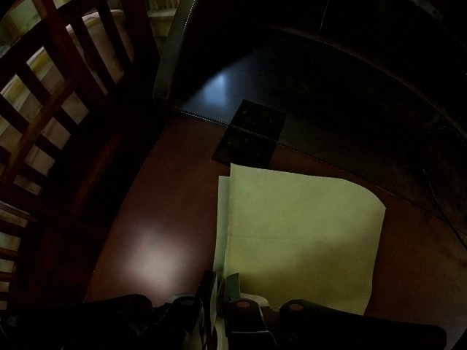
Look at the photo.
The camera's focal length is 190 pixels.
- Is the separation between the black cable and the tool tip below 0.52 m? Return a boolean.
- true
